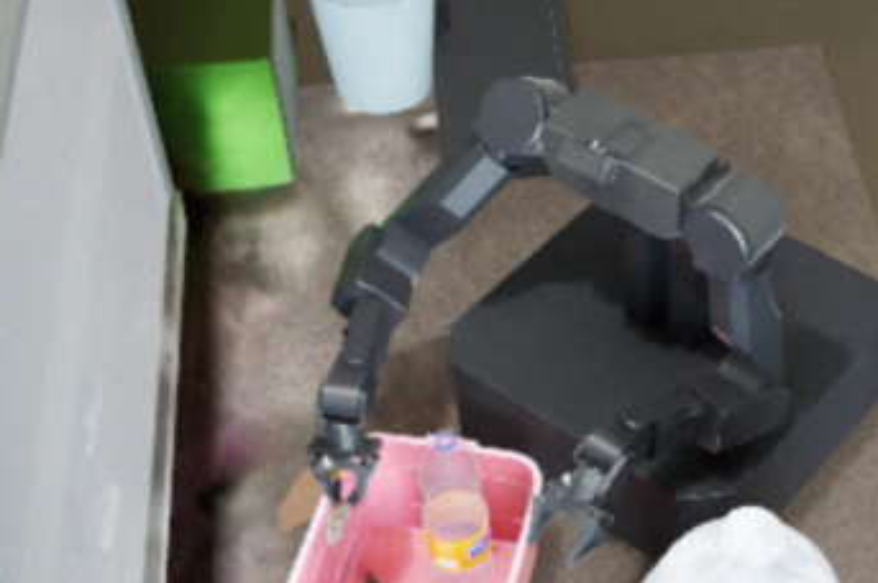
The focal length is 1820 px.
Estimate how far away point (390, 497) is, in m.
3.10
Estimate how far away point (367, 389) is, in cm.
275.2
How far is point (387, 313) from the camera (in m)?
2.88
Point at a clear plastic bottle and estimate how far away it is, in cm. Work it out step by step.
Pixel: (451, 535)
Edges: (422, 517), (488, 510)
Span in pixels = sqrt((488 - 422)**2 + (517 - 510)**2) = 66 px
Real span ~ 10.6 cm
Depth = focal length * real span / span in pixels = 1820 * 10.6 / 66 = 292.3 cm
